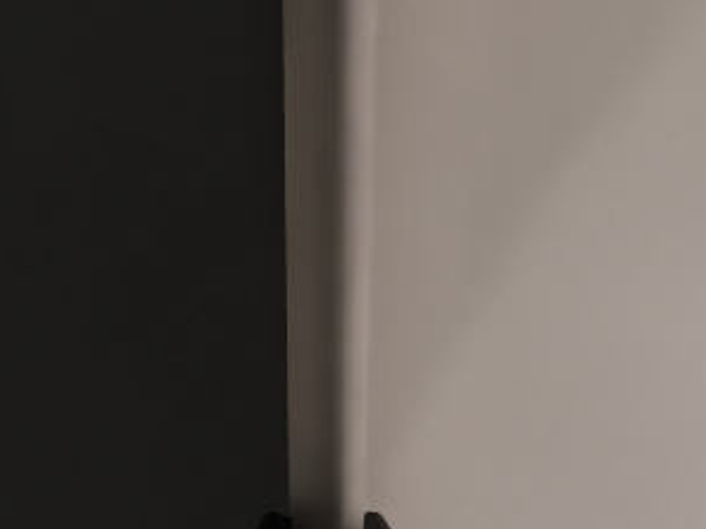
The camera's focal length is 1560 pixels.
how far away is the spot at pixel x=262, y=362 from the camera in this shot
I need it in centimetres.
I'd say 26.6 centimetres.
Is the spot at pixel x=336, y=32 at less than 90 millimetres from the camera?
No
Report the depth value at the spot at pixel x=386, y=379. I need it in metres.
Estimated at 0.159 metres.
